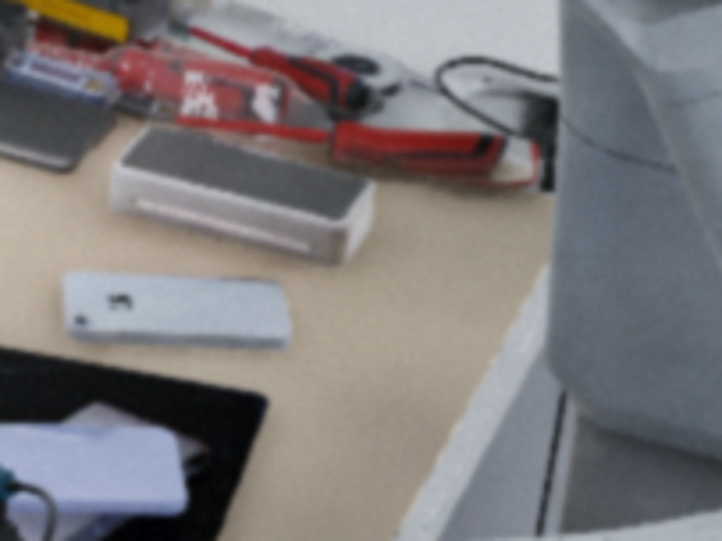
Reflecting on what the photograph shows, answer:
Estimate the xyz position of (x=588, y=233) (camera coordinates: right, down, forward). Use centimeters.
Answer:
(9.4, -1.5, 187.6)

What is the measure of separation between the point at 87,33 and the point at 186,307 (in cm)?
28.6

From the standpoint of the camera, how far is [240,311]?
7.425 ft

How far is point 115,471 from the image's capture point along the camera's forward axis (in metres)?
2.08

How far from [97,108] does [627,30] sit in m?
0.83

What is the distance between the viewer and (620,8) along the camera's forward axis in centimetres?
165.1

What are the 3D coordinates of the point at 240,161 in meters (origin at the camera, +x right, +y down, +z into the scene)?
(-0.063, -0.057, 2.364)

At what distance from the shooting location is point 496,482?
9.413 feet

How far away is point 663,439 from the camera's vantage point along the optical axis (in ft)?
6.31

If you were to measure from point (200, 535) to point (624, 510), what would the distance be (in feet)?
0.72

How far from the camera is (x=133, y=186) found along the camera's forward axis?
7.688 feet

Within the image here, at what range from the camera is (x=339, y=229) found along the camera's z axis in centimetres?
231.9

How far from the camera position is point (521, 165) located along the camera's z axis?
7.908 feet
